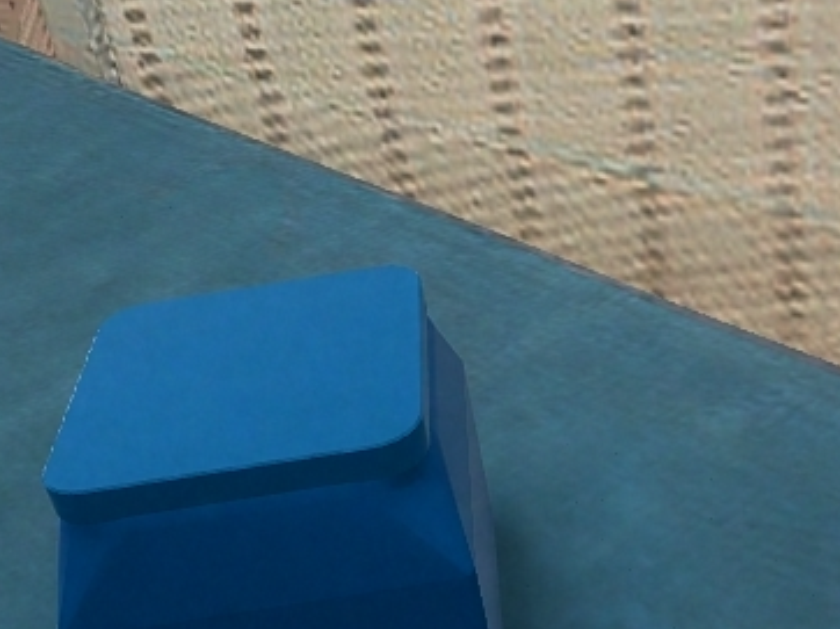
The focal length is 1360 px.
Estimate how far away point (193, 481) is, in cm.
19.2
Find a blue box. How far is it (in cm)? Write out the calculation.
Location: (198, 558)
Edges: (58, 565), (489, 499)
Span in pixels = √((489 - 58)² + (565 - 499)²) = 436 px
True span ≈ 6.9 cm
Distance from the camera = focal length · true span / span in pixels = 1360 · 6.9 / 436 = 21.5 cm
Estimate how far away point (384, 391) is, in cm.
20.3
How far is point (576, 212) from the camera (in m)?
0.571
